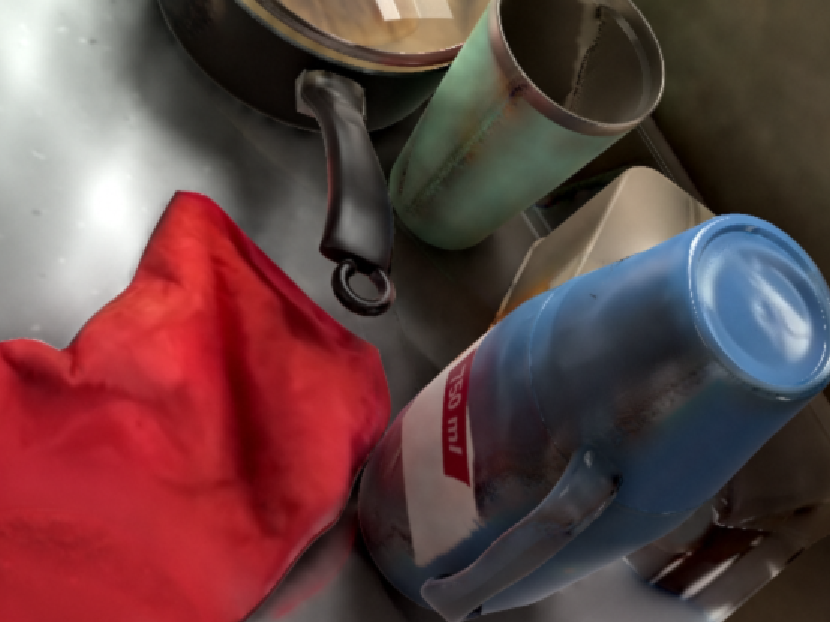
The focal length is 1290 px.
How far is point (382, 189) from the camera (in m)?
0.538
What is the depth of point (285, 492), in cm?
54.4
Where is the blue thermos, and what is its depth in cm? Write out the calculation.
Position in the image: (471, 438)
Endpoints: (435, 377), (587, 575)
Size in pixels = √((587 - 435)² + (575 - 377)²) = 250 px
Actual size ≈ 10.1 cm
Distance = focal length · actual size / size in pixels = 1290 · 10.1 / 250 = 52.1 cm
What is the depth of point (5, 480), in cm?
50.3
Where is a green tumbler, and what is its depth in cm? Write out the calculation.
Position in the image: (553, 96)
Endpoints: (465, 43), (568, 178)
Size in pixels = √((568 - 465)² + (178 - 43)²) = 170 px
Actual size ≈ 7.8 cm
Distance = focal length · actual size / size in pixels = 1290 · 7.8 / 170 = 59.2 cm
